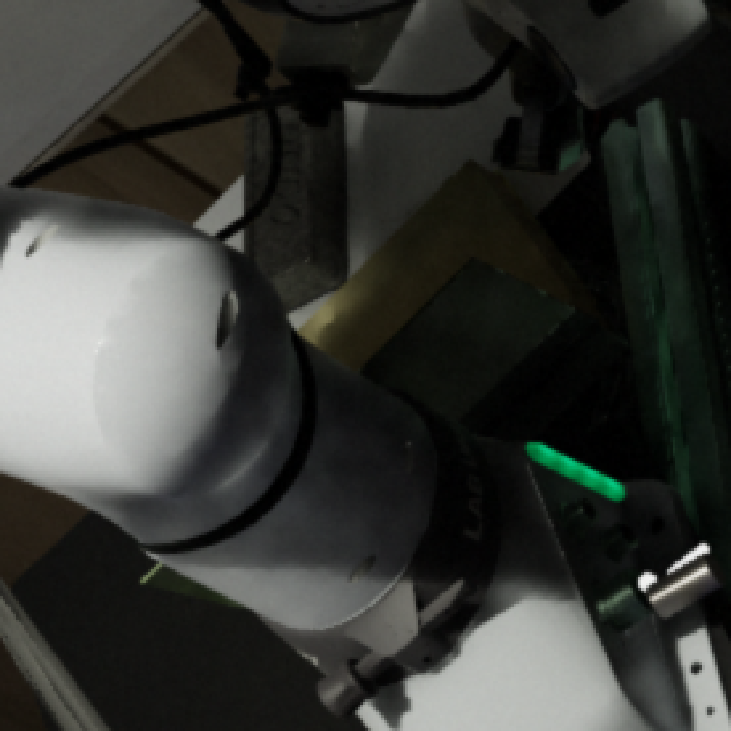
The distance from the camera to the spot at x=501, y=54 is 121 centimeters.
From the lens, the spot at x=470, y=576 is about 120 centimeters away.
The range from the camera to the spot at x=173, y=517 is 109 centimeters.
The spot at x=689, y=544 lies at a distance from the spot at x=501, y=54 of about 24 centimeters.
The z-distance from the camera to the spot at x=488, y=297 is 128 centimeters.
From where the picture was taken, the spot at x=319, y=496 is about 115 centimeters away.
